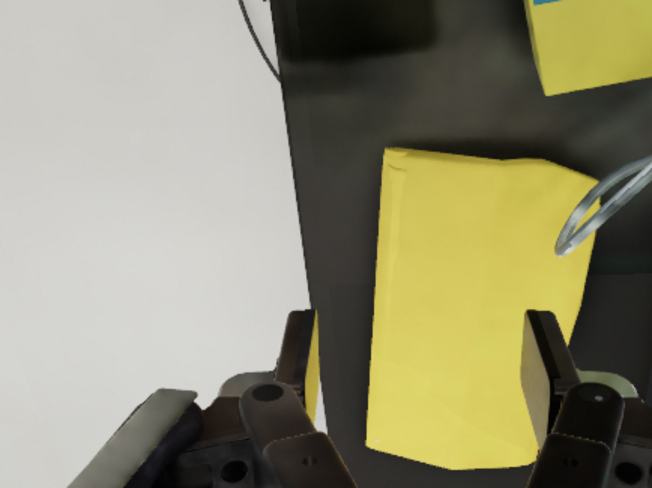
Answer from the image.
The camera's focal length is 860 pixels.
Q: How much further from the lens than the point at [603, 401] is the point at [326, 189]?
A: 185mm
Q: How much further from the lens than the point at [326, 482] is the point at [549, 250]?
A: 206mm
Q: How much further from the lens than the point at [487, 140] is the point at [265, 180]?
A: 888mm
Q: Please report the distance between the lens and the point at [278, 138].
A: 1179mm
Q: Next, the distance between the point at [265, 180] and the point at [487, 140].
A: 901mm
